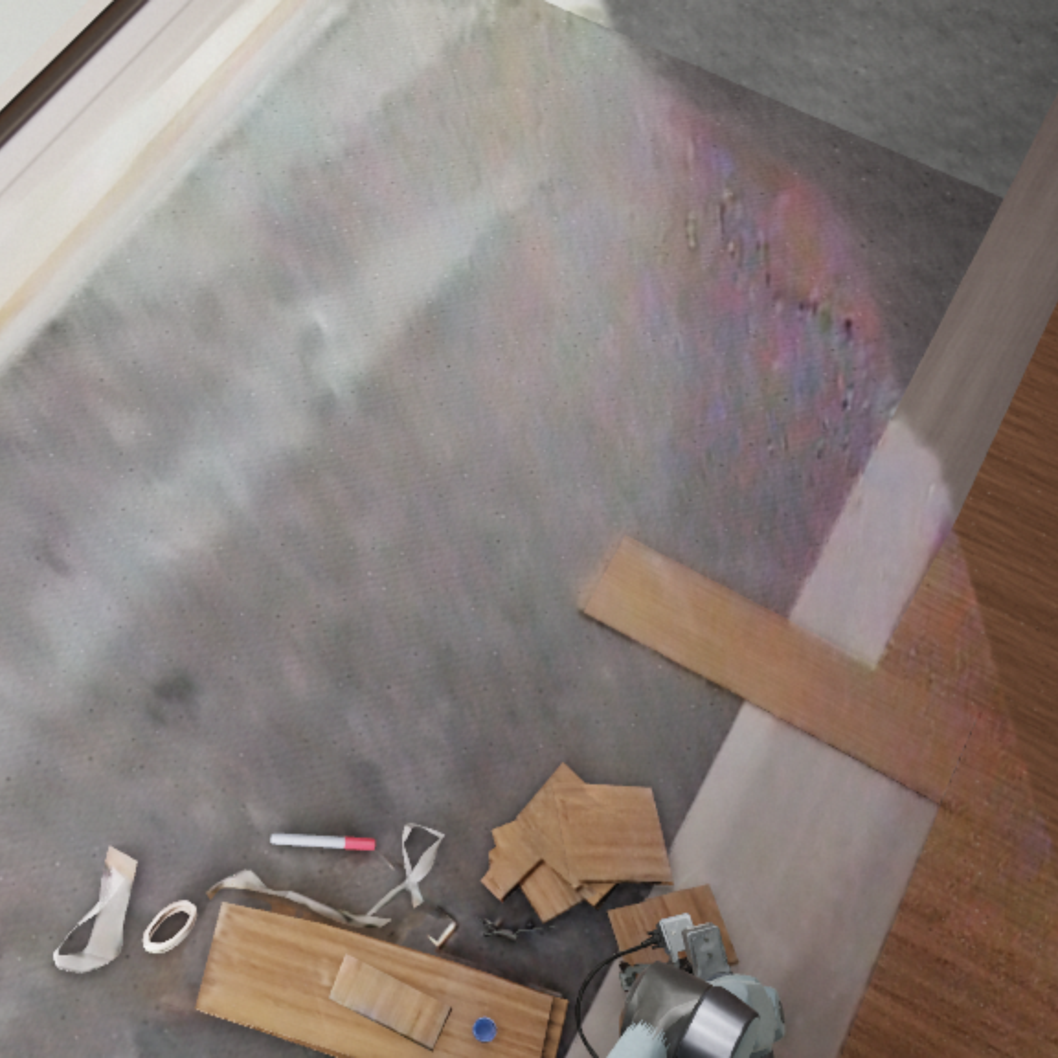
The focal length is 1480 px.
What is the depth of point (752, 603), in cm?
231.7
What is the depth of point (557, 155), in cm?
278.4
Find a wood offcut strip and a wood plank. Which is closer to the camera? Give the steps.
Wood offcut strip: pixel (401, 1014), depth ≈ 195.8 cm
Wood plank: pixel (728, 623), depth ≈ 229.8 cm
Compare the depths: 195.8 < 229.8
Closer to the camera: wood offcut strip
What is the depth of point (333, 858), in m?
2.097
